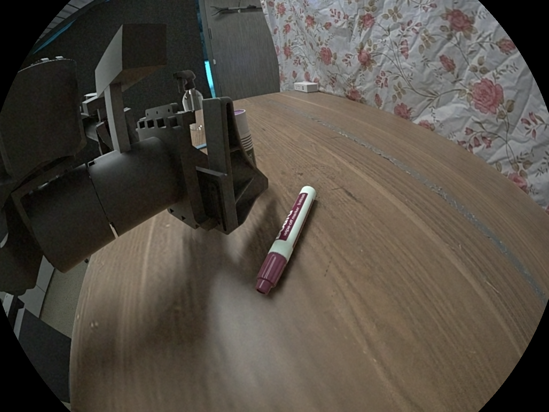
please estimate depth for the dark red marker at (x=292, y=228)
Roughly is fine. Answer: 0.17 metres
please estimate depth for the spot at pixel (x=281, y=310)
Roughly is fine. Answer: 0.13 metres
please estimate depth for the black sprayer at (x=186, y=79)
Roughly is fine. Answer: 0.41 metres
